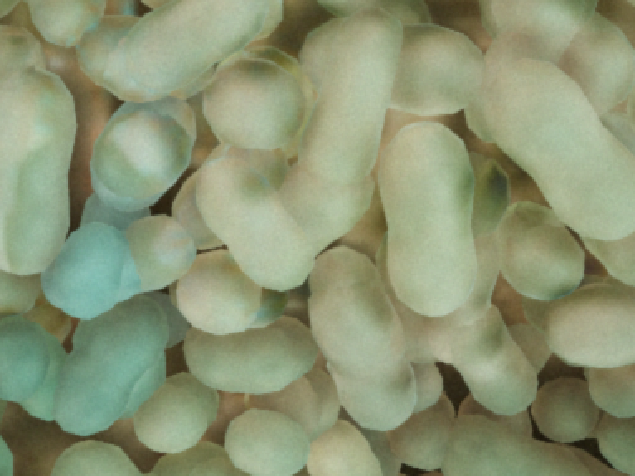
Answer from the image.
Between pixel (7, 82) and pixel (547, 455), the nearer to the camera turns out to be pixel (7, 82).
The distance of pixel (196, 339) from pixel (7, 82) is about 54 millimetres.
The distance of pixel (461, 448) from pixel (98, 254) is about 78 millimetres.
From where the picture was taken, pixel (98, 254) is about 144 millimetres away.
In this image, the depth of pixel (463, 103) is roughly 147 millimetres.
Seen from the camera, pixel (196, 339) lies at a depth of 165 millimetres.
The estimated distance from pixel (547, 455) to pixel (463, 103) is 75 millimetres.
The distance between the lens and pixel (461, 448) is 180 millimetres.
